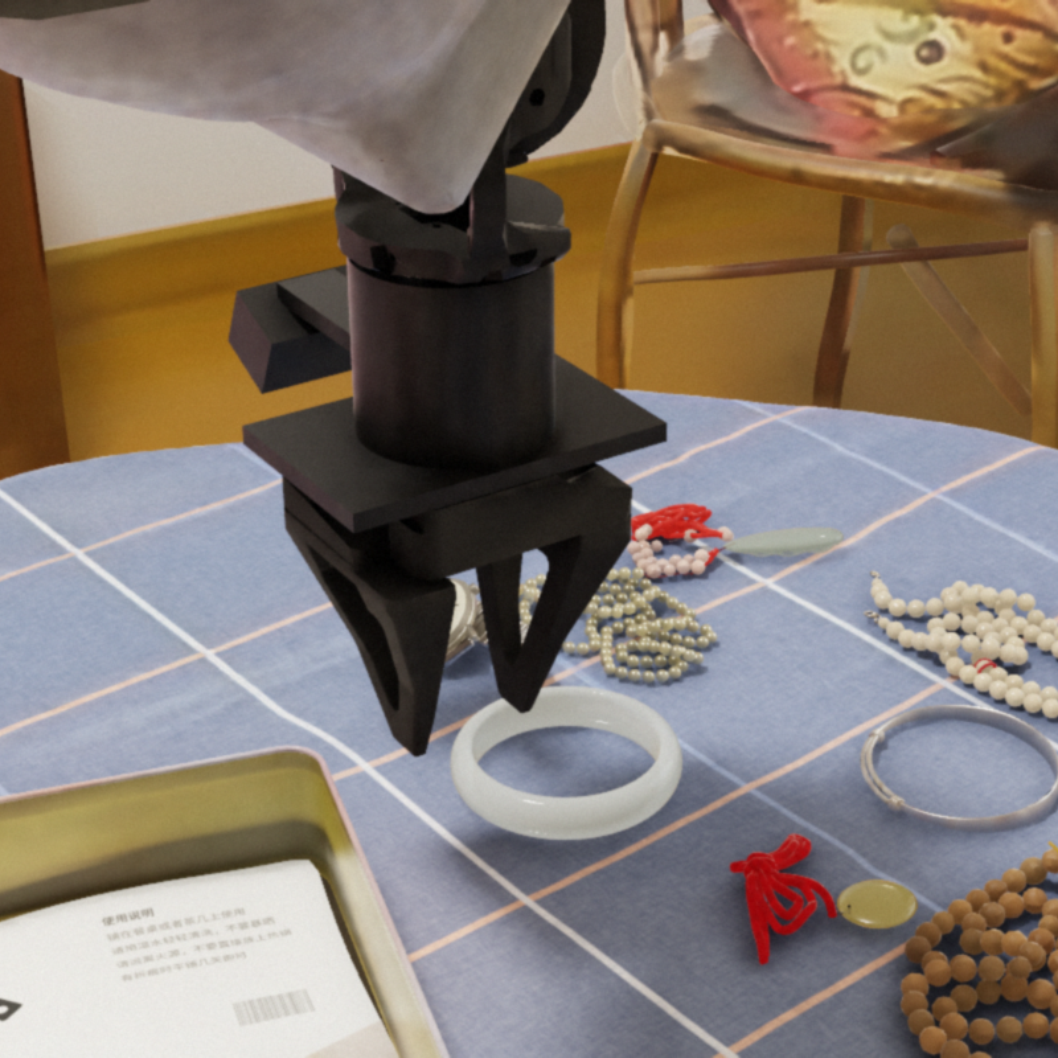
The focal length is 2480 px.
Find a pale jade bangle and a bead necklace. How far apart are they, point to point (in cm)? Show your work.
Pale jade bangle: at (632, 716), depth ≈ 83.0 cm
Bead necklace: at (679, 651), depth ≈ 87.1 cm
Difference across the image ≈ 2.6 cm
Depth difference = 87.1 − 83.0 = 4.1 cm
Straight-line distance = √(difference across the image² + depth difference²) = √(2.6² + 4.1²) = 4.9 cm
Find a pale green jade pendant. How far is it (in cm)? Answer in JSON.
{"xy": [825, 540], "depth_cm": 93.9}
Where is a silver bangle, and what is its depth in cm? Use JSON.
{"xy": [893, 803], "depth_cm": 79.8}
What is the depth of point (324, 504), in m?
0.672
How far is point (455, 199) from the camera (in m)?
0.548
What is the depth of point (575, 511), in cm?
70.5
